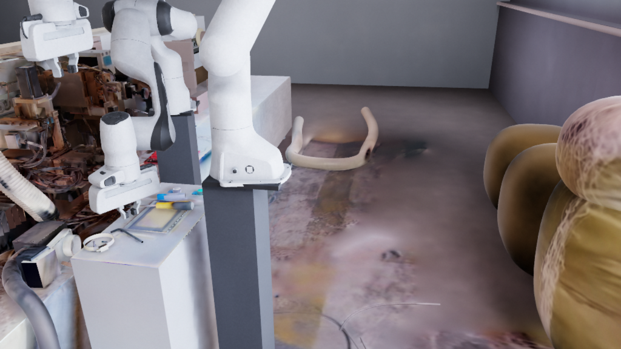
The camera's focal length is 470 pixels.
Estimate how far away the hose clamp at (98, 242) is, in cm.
134.7
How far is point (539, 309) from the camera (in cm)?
190.9
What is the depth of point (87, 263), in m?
1.253
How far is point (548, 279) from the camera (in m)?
1.780
